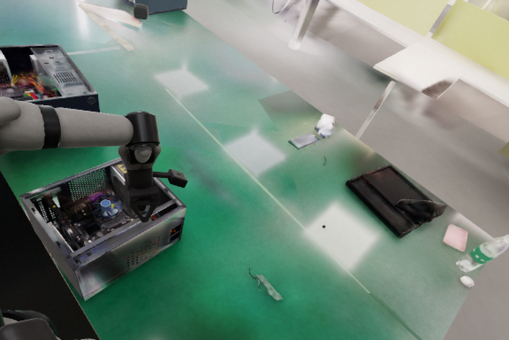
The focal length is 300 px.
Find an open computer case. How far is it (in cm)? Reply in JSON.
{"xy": [77, 251], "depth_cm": 72.8}
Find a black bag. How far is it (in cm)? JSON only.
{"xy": [408, 206], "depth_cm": 134.5}
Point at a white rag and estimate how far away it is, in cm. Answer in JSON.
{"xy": [327, 123], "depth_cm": 167.6}
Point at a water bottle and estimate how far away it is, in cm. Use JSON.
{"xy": [490, 249], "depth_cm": 111.7}
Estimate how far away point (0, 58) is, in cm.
115.6
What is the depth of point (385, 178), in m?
1.505
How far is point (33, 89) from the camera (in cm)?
132.5
